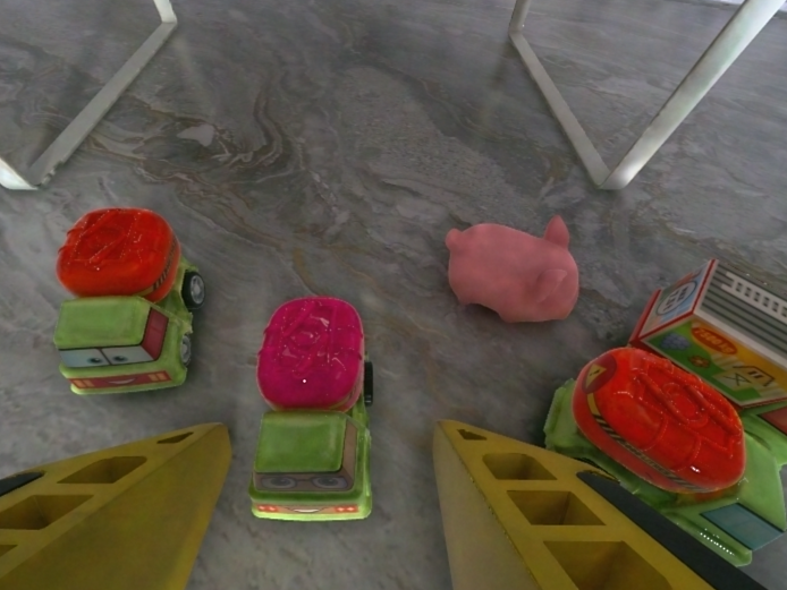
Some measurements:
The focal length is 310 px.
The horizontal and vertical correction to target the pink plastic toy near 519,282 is six centimetres to the right and four centimetres up.
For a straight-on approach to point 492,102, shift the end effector nine centimetres to the right and twelve centimetres up.
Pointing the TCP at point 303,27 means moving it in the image up.
